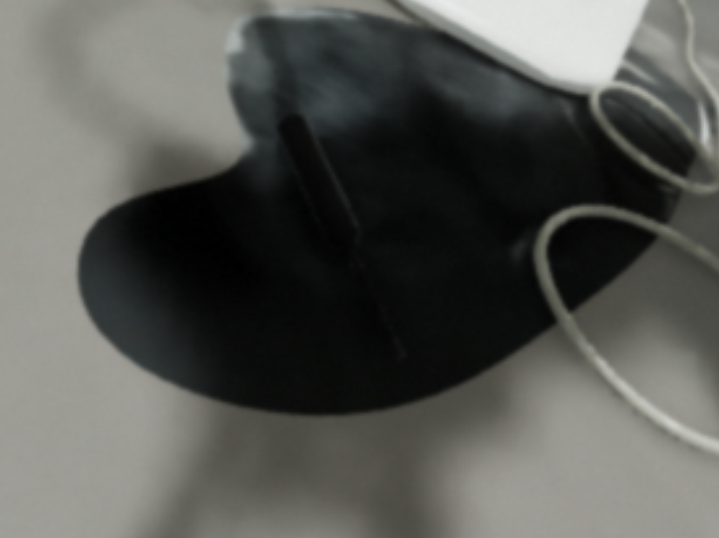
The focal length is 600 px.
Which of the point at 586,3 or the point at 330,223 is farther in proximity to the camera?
the point at 586,3

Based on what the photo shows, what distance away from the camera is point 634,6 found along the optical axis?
0.312m

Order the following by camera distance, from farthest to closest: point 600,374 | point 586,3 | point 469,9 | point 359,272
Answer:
point 586,3 → point 469,9 → point 600,374 → point 359,272

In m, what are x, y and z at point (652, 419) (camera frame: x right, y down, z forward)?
(0.089, 0.045, 0.198)

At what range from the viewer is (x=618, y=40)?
30.8 cm

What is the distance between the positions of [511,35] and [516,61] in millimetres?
13

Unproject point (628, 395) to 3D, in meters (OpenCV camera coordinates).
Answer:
(0.083, 0.038, 0.198)

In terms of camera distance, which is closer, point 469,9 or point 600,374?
point 600,374

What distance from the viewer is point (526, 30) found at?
28.8cm

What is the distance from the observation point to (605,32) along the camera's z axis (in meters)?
0.305

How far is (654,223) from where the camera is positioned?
26.1 cm

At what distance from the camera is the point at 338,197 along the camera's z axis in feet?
0.603

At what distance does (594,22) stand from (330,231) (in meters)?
0.213

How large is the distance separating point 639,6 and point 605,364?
21.5 cm

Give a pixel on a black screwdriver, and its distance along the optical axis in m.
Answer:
(328, 212), 0.181 m

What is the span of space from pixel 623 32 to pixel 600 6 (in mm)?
19

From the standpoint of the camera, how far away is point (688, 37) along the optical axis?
41.9 centimetres

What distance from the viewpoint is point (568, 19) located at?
300 millimetres
